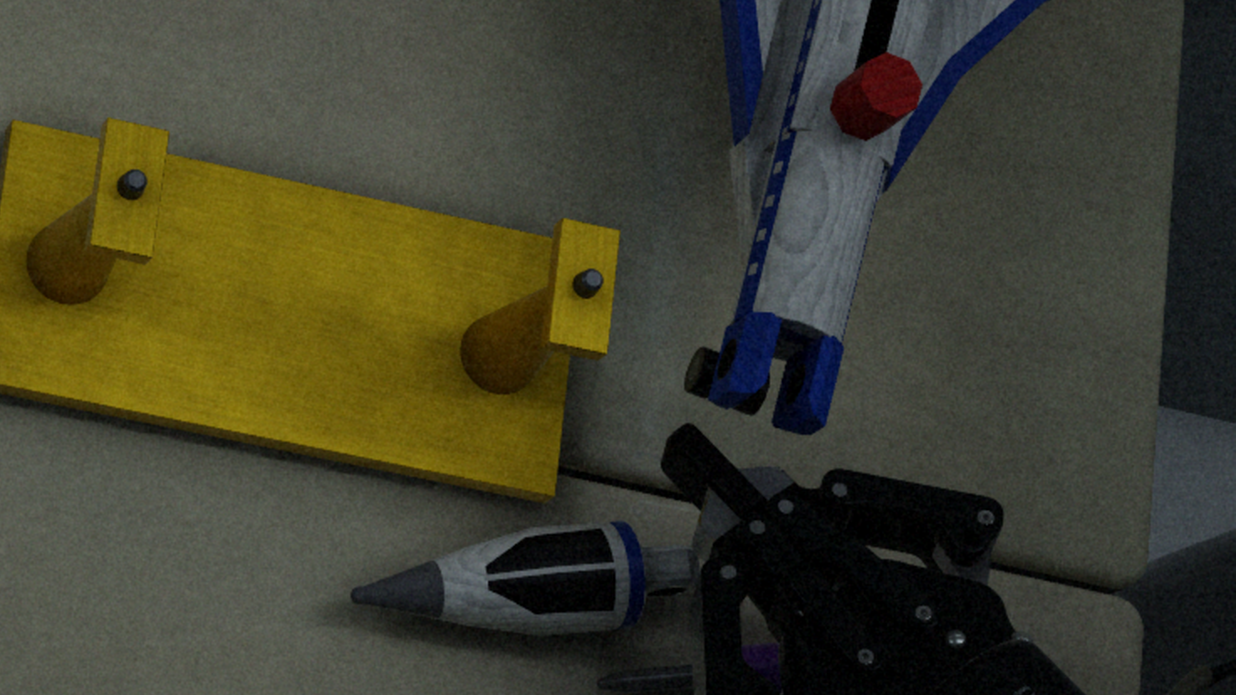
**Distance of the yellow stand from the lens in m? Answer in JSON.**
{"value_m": 1.38}

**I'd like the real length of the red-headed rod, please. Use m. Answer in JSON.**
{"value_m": 0.03}

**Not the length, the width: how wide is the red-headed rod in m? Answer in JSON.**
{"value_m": 0.02}

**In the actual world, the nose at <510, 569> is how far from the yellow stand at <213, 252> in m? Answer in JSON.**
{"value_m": 0.14}

